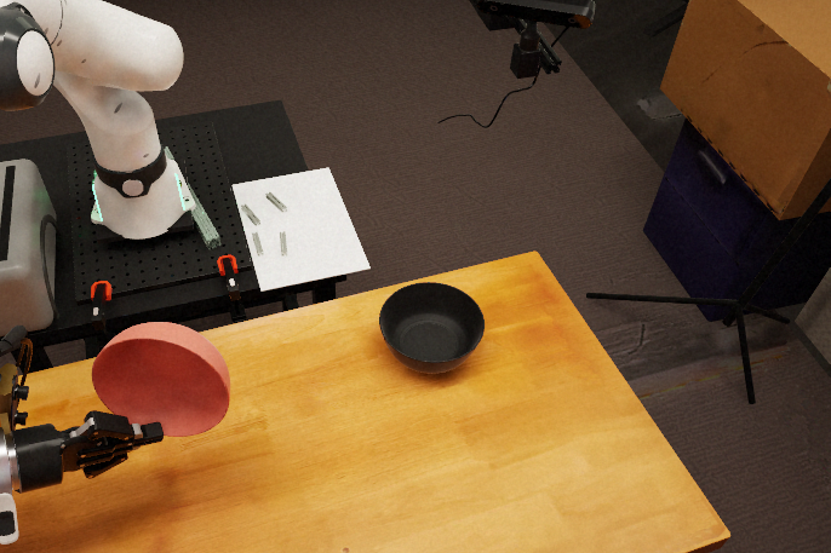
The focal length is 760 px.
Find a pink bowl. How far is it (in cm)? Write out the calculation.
Position in the image: (179, 385)
Opposite edges: (96, 355), (230, 398)
Apparent size = √((230 - 96)² + (398 - 355)²) = 141 px
True size ≈ 16.9 cm
Depth = focal length · true size / apparent size = 760 · 16.9 / 141 = 91.1 cm
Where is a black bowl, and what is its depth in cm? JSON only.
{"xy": [441, 334], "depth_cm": 127.1}
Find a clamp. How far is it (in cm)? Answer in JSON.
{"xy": [236, 310], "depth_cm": 132.2}
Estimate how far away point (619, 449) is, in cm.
112.9
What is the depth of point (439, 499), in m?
1.075
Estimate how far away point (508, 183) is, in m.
2.690
